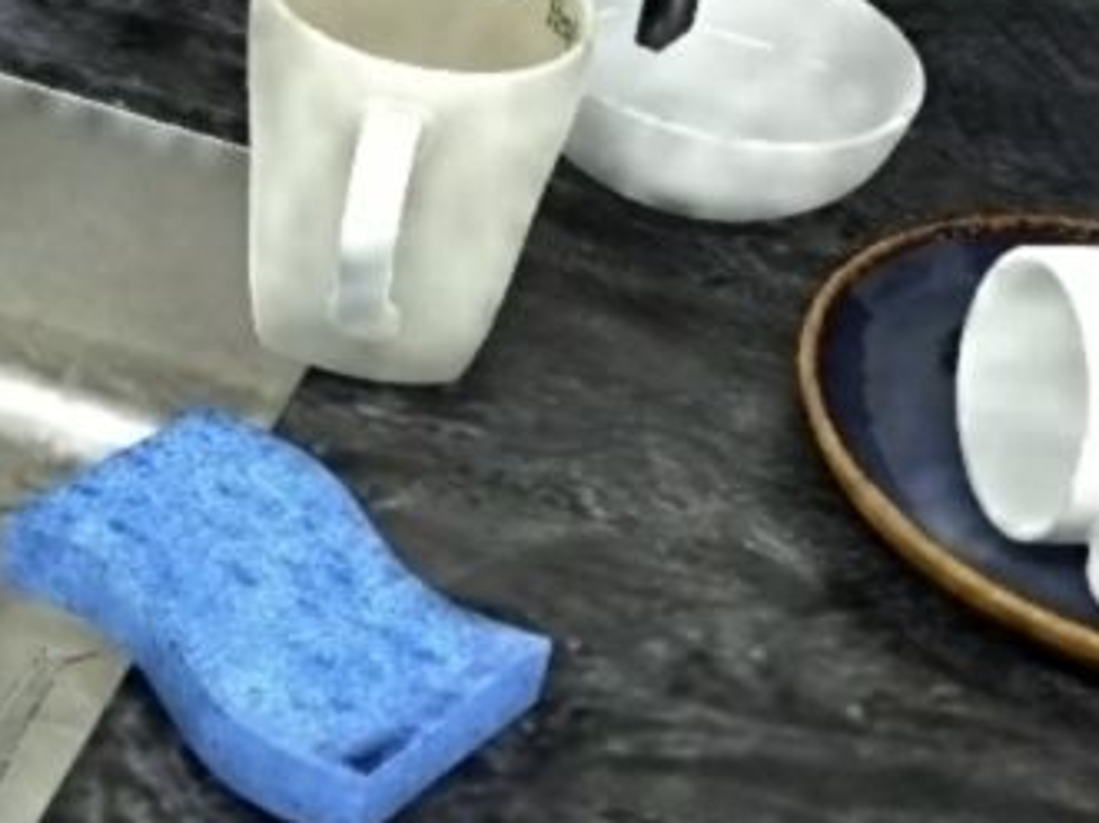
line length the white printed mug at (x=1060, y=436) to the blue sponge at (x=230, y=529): 25.0 centimeters
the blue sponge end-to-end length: 11.9 centimeters
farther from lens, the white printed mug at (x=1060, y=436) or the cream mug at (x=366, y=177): the white printed mug
